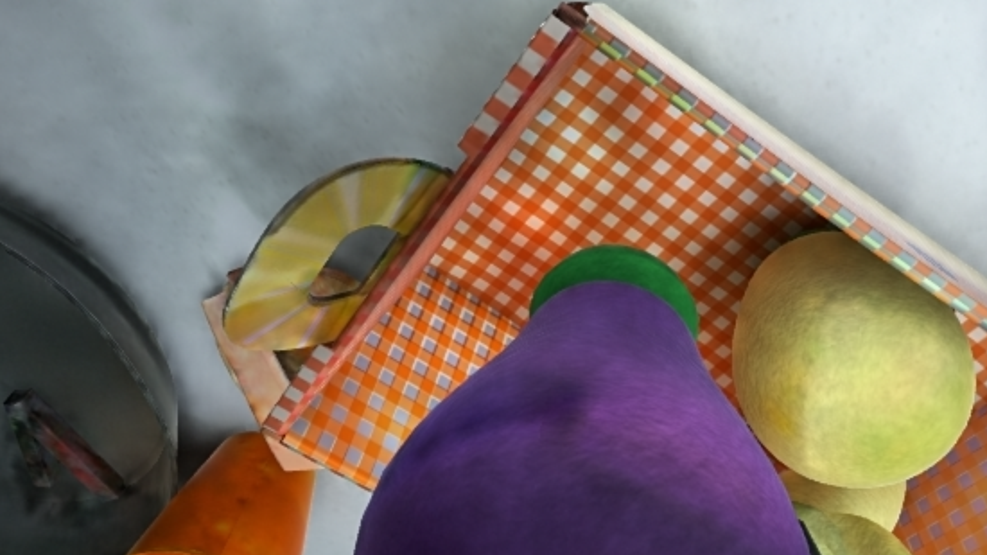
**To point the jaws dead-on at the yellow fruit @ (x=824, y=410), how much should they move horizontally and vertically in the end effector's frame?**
Move 0.074 m right and 0.017 m down.

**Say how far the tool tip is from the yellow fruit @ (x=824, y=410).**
Looks like 0.123 m.

